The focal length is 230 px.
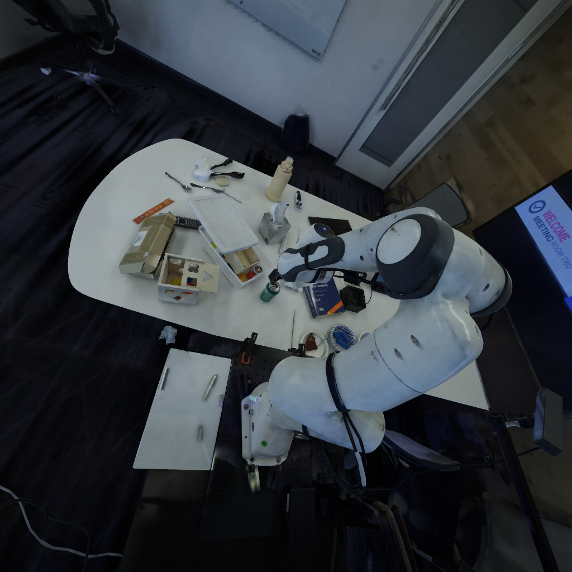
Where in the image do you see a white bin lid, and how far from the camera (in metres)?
(227,234), 1.033 metres

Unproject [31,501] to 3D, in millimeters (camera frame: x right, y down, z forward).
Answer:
(-514, 435, 463)

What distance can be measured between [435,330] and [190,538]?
755 mm

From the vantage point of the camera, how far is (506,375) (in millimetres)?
1378

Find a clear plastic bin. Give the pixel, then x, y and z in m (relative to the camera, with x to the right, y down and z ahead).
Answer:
(227, 270), at (-0.261, -0.070, 1.016)

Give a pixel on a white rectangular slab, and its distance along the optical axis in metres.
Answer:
(189,433), 0.644 metres

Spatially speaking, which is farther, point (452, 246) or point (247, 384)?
point (247, 384)

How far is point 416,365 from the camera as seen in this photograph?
0.30m

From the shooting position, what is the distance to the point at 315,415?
0.40 metres

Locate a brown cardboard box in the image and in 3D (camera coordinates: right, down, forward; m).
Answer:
[161,227], at (-0.502, -0.235, 0.923)

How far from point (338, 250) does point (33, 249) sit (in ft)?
6.46

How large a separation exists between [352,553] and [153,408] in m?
1.73

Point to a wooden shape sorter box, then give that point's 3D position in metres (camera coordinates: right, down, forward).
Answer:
[170,267], at (-0.473, -0.074, 0.940)

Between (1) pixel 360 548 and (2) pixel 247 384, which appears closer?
(2) pixel 247 384

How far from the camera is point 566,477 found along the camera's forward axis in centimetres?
124.7

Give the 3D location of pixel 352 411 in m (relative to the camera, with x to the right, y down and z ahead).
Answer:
(0.121, 0.230, 0.421)

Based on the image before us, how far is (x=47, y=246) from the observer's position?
1.50 m

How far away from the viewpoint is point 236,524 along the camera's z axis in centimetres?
59.6

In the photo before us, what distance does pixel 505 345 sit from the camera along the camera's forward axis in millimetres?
1425

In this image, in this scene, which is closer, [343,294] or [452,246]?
[452,246]

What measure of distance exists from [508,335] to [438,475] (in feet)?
3.23

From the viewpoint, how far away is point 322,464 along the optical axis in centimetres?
67.5
